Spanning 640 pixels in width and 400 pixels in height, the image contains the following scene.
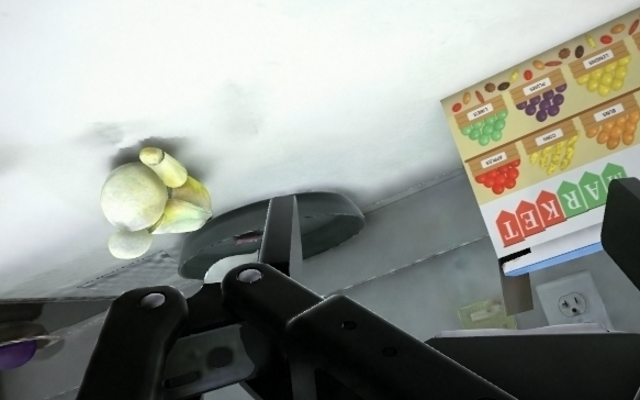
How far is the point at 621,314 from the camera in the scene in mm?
699

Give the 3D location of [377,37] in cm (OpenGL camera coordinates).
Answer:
(4.1, 11.6, -41.0)

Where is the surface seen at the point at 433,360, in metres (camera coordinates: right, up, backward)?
(0.017, -0.024, -0.084)

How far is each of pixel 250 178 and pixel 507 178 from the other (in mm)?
259

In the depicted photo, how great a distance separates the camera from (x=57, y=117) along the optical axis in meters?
0.393

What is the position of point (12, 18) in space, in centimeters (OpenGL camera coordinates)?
(-15.5, 9.2, -29.6)

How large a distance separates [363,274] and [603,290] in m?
0.324

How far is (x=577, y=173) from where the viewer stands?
0.483 metres

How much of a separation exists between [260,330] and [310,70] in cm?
34.3

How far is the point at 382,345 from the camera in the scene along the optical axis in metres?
0.088

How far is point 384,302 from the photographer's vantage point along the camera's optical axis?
2.773ft

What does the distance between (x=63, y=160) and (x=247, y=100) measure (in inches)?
5.95

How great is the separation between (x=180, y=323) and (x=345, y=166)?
1.813ft

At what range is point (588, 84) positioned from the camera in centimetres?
48.8

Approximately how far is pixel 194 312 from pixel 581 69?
18.66 inches

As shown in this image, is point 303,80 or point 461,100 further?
point 461,100

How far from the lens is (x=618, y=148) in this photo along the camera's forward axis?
470mm

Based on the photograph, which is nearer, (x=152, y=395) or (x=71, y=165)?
(x=152, y=395)

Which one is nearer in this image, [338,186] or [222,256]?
[338,186]

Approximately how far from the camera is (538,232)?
0.492 m

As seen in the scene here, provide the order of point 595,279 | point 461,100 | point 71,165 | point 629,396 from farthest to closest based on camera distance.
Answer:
point 595,279
point 461,100
point 71,165
point 629,396

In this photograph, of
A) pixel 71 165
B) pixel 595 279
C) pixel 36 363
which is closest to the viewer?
pixel 71 165

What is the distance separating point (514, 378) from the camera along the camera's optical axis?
89mm
